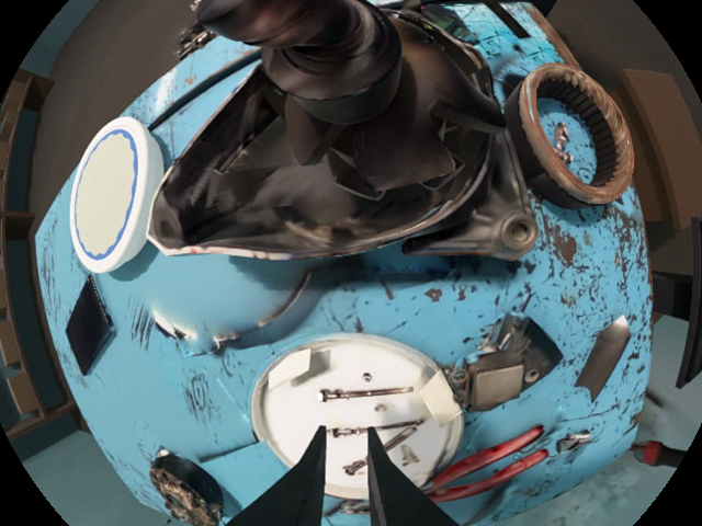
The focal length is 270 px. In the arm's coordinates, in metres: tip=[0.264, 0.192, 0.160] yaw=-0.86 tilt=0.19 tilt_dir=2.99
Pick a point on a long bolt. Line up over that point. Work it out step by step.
Long bolt: at (325, 398)
Where the gripper would land: (363, 378)
Offset right in the picture ~ -0.026 m
Offset up in the picture ~ -0.017 m
Picture right, in the arm's axes = (cos(yaw), sin(yaw)) = (cos(-0.86), sin(-0.86)) = (0.652, -0.758)
Picture up, in the arm's axes = (-sin(yaw), cos(yaw)) = (0.758, 0.652)
Move = offset right * picture right + offset up * picture up = -0.026 * (0.652, -0.758) + (-0.017) * (0.758, 0.652) = (-0.030, 0.009) m
New position = tip + move = (0.264, 0.192) + (-0.030, 0.009) = (0.234, 0.201) m
Length of the move = sqrt((-0.030)**2 + 0.009**2) = 0.031 m
Lined up before moving (within 0.02 m)? 0.031 >= 0.02, so no
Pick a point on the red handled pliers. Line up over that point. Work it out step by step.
Red handled pliers: at (459, 471)
Where the gripper would land: (363, 378)
Offset right in the picture ~ 0.083 m
Offset up in the picture ~ -0.092 m
Picture right, in the arm's axes = (cos(yaw), sin(yaw)) = (cos(-0.86), sin(-0.86)) = (0.652, -0.758)
Picture up, in the arm's axes = (-sin(yaw), cos(yaw)) = (0.758, 0.652)
Move = offset right * picture right + offset up * picture up = 0.083 * (0.652, -0.758) + (-0.092) * (0.758, 0.652) = (-0.016, -0.123) m
New position = tip + move = (0.264, 0.192) + (-0.016, -0.123) = (0.248, 0.069) m
Length of the move = sqrt((-0.016)**2 + (-0.123)**2) = 0.124 m
Lined up before moving (within 0.02 m)? 0.124 >= 0.02, so no
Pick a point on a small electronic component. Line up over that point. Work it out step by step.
Small electronic component: at (491, 382)
Where the gripper would land: (363, 378)
Offset right in the picture ~ 0.086 m
Offset up in the picture ~ 0.005 m
Picture right, in the arm's axes = (cos(yaw), sin(yaw)) = (cos(-0.86), sin(-0.86)) = (0.652, -0.758)
Picture up, in the arm's axes = (-sin(yaw), cos(yaw)) = (0.758, 0.652)
Move = offset right * picture right + offset up * picture up = 0.086 * (0.652, -0.758) + 0.005 * (0.758, 0.652) = (0.060, -0.062) m
New position = tip + move = (0.264, 0.192) + (0.060, -0.062) = (0.324, 0.130) m
Length of the move = sqrt(0.060**2 + (-0.062)**2) = 0.086 m
Lined up before moving (within 0.02 m)? 0.086 >= 0.02, so no
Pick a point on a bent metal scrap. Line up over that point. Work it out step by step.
Bent metal scrap: at (619, 334)
Where the gripper would land: (363, 378)
Offset right in the picture ~ 0.230 m
Offset up in the picture ~ 0.019 m
Picture right, in the arm's axes = (cos(yaw), sin(yaw)) = (cos(-0.86), sin(-0.86)) = (0.652, -0.758)
Picture up, in the arm's axes = (-sin(yaw), cos(yaw)) = (0.758, 0.652)
Move = offset right * picture right + offset up * picture up = 0.230 * (0.652, -0.758) + 0.019 * (0.758, 0.652) = (0.164, -0.162) m
New position = tip + move = (0.264, 0.192) + (0.164, -0.162) = (0.428, 0.030) m
Length of the move = sqrt(0.164**2 + (-0.162)**2) = 0.231 m
Lined up before moving (within 0.02 m)? 0.231 >= 0.02, so no
